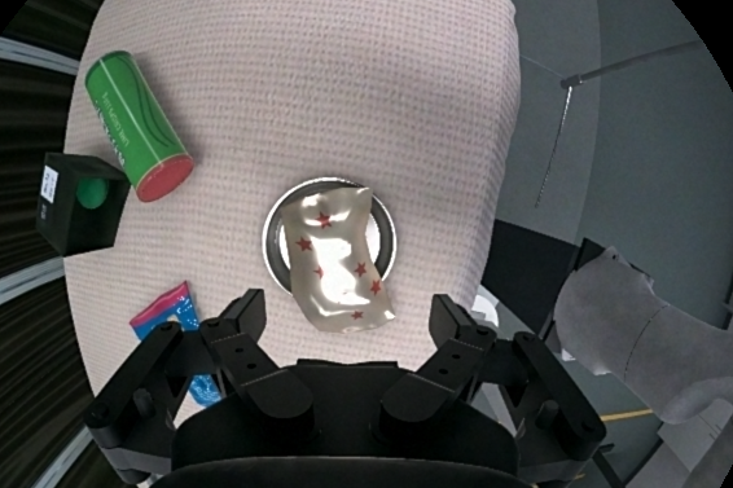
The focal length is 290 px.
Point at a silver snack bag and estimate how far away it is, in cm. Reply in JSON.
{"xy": [338, 302], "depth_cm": 28.7}
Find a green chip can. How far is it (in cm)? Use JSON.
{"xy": [148, 137], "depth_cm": 21.8}
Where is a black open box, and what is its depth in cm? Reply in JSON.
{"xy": [53, 206], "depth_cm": 21.2}
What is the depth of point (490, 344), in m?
0.092
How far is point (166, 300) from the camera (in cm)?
32.5
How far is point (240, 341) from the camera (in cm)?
8.2
